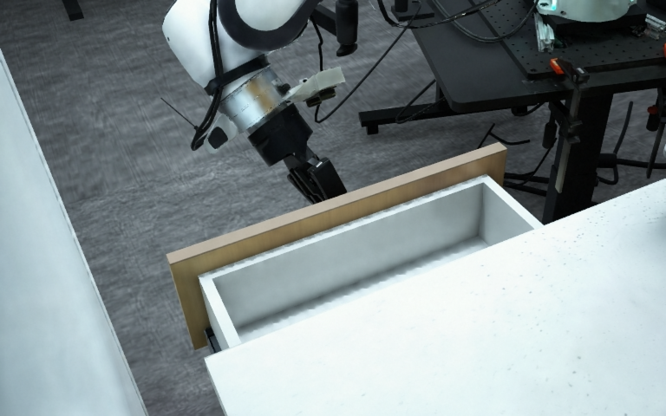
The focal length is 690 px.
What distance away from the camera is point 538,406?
21.77 inches

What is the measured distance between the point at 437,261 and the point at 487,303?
0.276 metres

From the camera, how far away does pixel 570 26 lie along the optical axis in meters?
1.253

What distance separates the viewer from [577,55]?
4.055 feet

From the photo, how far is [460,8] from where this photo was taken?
1453 millimetres

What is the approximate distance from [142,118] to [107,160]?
28.2 centimetres

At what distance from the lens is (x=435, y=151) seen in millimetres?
2351

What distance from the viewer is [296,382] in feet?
1.920

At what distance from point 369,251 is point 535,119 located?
1770 mm

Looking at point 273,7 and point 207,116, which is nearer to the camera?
point 273,7

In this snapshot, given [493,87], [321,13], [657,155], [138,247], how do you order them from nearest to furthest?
[321,13] → [493,87] → [138,247] → [657,155]

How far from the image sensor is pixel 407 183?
2.791 feet

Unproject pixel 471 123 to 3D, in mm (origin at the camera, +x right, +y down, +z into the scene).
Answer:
(495, -303, 2469)

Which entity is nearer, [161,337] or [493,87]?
[493,87]

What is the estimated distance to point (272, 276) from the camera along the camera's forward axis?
0.824 meters

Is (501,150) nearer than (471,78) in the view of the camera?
Yes

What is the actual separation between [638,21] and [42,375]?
1296 mm

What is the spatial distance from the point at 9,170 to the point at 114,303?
165.5cm

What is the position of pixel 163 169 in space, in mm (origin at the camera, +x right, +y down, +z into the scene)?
(-582, -133, 2369)

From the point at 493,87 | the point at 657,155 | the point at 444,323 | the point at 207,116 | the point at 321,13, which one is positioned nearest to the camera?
the point at 444,323

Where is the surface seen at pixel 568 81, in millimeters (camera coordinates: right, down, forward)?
(408, -220, 1195)

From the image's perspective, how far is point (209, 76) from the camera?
33.32 inches

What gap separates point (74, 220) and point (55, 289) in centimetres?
197.1
